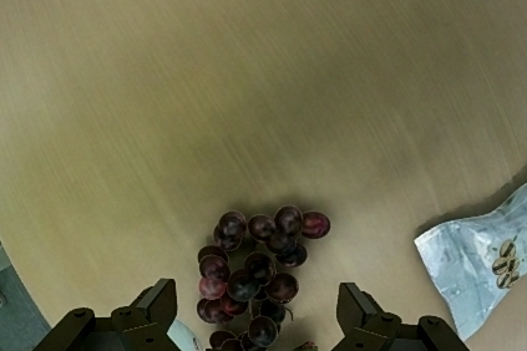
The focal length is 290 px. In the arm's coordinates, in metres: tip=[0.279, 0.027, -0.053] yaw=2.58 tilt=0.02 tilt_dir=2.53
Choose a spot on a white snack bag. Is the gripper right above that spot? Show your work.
White snack bag: pixel (476, 245)
Spot straight below the gripper: (257, 278)
Offset right in the image ≈ 0.174 m
Offset up in the image ≈ 0.017 m
Image right, in the arm's axes = (cos(yaw), sin(yaw)) = (cos(2.58), sin(2.58)) = (-0.846, 0.533)
Image up, in the arm's axes = (-sin(yaw), cos(yaw)) = (-0.533, -0.846)
Move = offset right · image right + offset up · image up = 0.174 · (-0.846, 0.533) + 0.017 · (-0.533, -0.846) = (-0.156, 0.078) m
Goal = tip + move = (0.279, 0.027) + (-0.156, 0.078) = (0.123, 0.105) m
Length of the move = √((-0.156)² + 0.078²) = 0.174 m
Lined up (within 0.02 m)? 0.174 ≥ 0.02, so no
